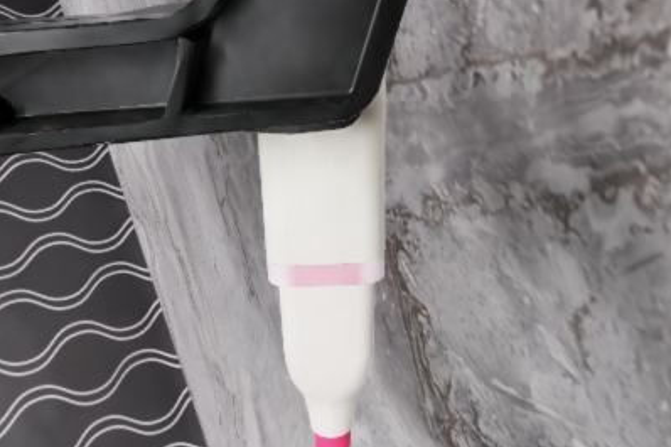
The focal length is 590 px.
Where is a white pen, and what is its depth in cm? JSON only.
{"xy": [300, 223], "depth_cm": 5.5}
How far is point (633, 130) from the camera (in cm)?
12.2
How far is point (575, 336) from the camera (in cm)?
14.5
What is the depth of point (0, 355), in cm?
47.3
